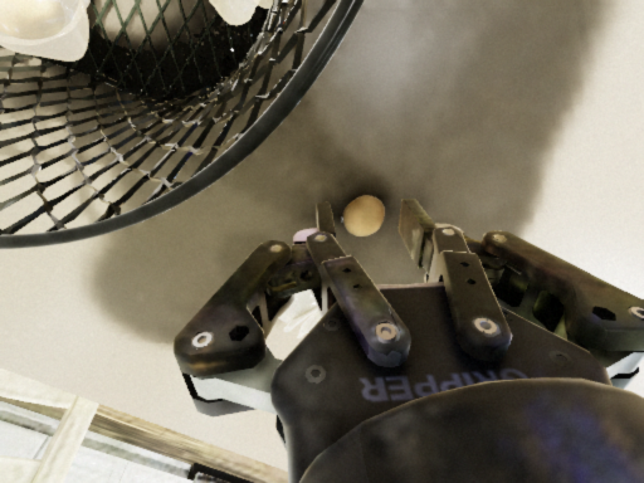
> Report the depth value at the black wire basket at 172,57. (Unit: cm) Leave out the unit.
13.2
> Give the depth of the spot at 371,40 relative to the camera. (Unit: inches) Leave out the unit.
5.4
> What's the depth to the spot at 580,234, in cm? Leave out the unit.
19.6
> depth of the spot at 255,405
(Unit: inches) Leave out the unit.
3.2
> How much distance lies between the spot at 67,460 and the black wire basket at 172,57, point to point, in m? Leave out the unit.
0.435
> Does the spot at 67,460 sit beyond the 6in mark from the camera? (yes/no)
yes
